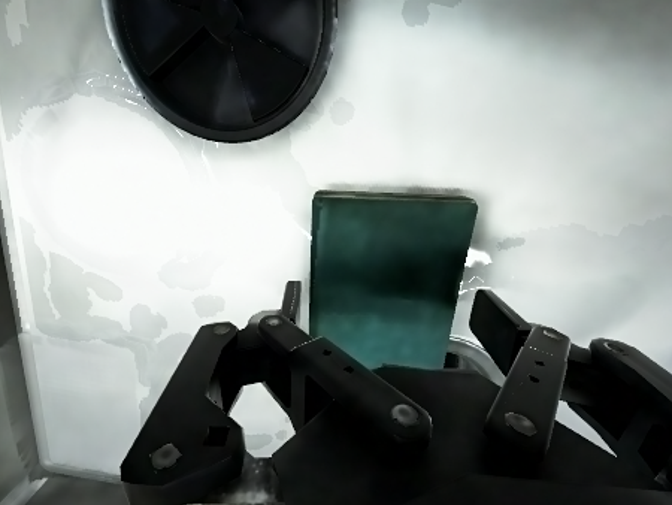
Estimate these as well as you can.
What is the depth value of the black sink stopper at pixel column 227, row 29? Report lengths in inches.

4.9 inches, roughly.

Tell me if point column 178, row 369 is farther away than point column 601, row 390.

No.

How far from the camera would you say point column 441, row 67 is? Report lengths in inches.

About 5.6 inches from the camera.

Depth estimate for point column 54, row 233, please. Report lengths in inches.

The camera is 6.2 inches from point column 54, row 233.

